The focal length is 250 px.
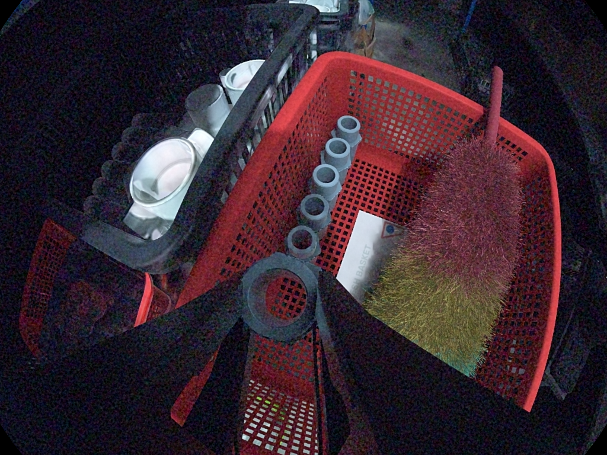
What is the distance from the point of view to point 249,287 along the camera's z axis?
0.070 metres

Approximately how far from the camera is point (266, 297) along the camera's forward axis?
0.819ft

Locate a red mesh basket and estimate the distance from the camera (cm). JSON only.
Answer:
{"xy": [363, 261], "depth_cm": 26.0}

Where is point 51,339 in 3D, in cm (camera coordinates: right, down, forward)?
(-41.1, 18.2, 22.5)

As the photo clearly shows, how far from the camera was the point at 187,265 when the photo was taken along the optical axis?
1.228ft

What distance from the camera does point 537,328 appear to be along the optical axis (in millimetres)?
128

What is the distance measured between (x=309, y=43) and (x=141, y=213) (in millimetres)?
480

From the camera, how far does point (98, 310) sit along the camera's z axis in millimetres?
222

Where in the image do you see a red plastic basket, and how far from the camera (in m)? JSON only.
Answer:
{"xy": [164, 305], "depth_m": 0.320}

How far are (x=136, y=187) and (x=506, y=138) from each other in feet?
1.184

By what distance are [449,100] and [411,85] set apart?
0.134 feet

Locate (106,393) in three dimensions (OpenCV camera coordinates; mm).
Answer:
(-24, 20, 19)

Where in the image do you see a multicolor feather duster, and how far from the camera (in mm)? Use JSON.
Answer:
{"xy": [466, 192], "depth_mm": 160}

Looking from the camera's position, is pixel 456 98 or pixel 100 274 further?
pixel 100 274

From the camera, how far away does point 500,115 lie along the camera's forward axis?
111.9 centimetres

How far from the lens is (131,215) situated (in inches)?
6.84

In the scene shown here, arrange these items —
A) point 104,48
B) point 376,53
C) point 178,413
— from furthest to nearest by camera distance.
point 376,53 > point 104,48 > point 178,413

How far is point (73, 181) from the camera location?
1.314ft

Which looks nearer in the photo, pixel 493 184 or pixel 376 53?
pixel 493 184

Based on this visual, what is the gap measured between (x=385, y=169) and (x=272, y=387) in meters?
0.279

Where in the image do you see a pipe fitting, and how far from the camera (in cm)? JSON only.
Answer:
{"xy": [253, 288], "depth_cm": 7.4}

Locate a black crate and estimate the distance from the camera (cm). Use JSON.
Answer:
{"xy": [197, 210], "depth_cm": 12.6}
